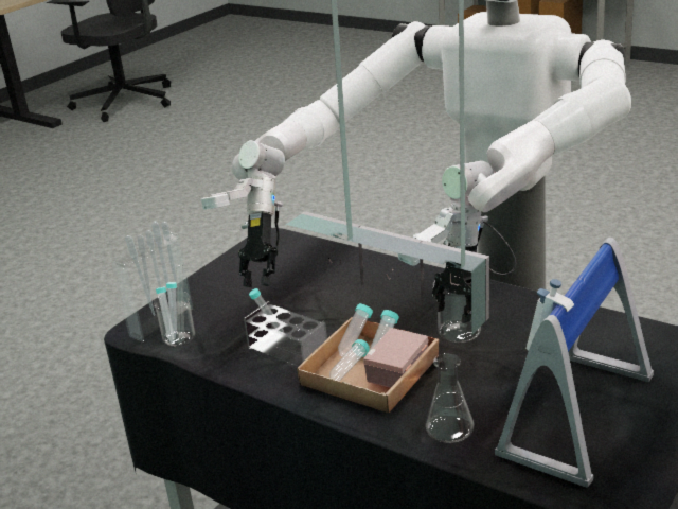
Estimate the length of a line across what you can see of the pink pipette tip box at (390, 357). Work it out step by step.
Actual span ≈ 13.2 cm
Edge pixels: (368, 382), (413, 333)
Span in the image = sqrt((413 - 368)^2 + (382 - 333)^2) = 67 px
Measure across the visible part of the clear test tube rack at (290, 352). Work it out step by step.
Actual span ≈ 9.8 cm
Edge pixels: (275, 357), (291, 311)
Span in the image = sqrt((291 - 275)^2 + (357 - 311)^2) = 49 px
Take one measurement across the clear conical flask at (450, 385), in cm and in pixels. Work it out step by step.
Actual span ≈ 15.6 cm
Edge pixels: (450, 353), (450, 442)
Span in the image = 442 - 353 = 89 px
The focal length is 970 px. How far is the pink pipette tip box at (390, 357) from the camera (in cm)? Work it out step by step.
Distance = focal length * actual span / span in the image = 970 * 13.2 / 67 = 191.1 cm
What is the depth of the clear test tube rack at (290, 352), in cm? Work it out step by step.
Distance = focal length * actual span / span in the image = 970 * 9.8 / 49 = 194.0 cm
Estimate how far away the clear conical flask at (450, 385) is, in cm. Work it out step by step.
Distance = focal length * actual span / span in the image = 970 * 15.6 / 89 = 170.0 cm
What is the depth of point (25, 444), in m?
2.984
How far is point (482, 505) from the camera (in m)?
1.608
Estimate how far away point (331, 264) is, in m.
2.284
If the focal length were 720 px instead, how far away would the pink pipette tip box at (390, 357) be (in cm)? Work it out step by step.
Distance = focal length * actual span / span in the image = 720 * 13.2 / 67 = 141.9 cm
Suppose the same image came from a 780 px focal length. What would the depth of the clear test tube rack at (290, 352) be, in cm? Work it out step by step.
Distance = focal length * actual span / span in the image = 780 * 9.8 / 49 = 156.0 cm
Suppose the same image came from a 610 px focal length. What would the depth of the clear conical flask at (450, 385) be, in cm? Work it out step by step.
Distance = focal length * actual span / span in the image = 610 * 15.6 / 89 = 106.9 cm
